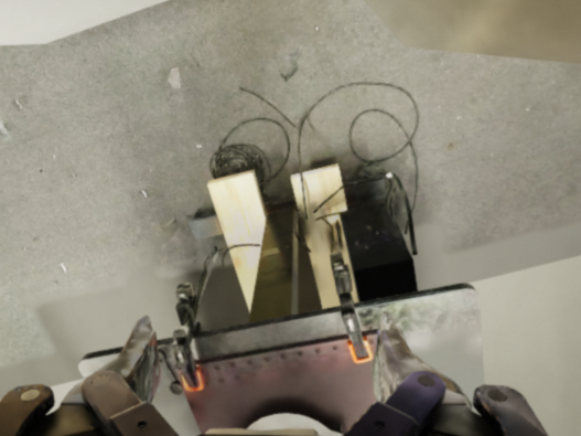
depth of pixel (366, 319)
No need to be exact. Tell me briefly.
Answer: About 0.6 metres.
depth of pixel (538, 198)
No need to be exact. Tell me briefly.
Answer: About 1.4 metres.
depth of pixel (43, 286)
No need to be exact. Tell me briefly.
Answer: About 1.5 metres.
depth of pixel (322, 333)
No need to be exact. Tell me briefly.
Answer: About 0.6 metres.
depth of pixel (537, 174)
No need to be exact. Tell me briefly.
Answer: About 1.4 metres.
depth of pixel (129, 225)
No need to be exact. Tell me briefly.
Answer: About 1.4 metres.
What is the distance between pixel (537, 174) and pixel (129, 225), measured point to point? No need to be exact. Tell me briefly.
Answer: ~1.3 metres
